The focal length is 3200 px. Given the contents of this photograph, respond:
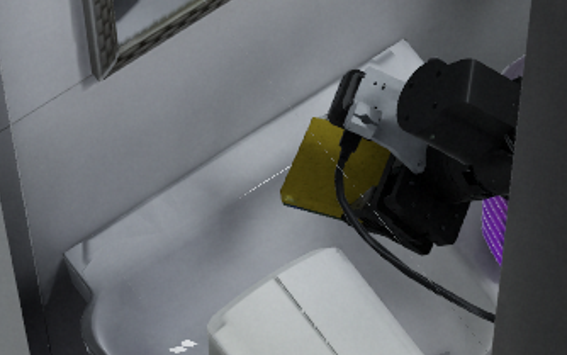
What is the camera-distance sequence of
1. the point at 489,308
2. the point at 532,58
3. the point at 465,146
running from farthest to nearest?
the point at 489,308 > the point at 465,146 > the point at 532,58

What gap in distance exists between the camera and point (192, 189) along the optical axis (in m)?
2.764

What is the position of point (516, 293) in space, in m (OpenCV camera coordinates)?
(0.128, 0.063, 1.758)

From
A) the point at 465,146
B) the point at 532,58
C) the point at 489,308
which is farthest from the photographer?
the point at 489,308

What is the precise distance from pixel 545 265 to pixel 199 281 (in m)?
1.110

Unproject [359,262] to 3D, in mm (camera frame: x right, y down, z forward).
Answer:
(67, 75, 2830)

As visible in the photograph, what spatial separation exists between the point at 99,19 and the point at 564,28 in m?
0.984

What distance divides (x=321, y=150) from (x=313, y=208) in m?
0.047

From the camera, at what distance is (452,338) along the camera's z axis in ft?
9.133

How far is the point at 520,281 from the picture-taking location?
1.742m

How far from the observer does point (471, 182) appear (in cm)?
232.4

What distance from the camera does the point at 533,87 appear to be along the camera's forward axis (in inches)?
61.37

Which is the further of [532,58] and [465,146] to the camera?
[465,146]

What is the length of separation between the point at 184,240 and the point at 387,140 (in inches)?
17.86

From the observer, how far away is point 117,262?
2.732m

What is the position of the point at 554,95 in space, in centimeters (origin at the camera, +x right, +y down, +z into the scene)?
(13.0, -3.9, 154.7)

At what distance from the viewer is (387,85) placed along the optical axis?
7.698ft

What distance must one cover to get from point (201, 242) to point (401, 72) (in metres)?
0.236

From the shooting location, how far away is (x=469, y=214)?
275.6 centimetres

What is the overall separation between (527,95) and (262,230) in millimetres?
1241

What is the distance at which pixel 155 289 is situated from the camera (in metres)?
2.767

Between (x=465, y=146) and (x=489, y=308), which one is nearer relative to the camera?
(x=465, y=146)
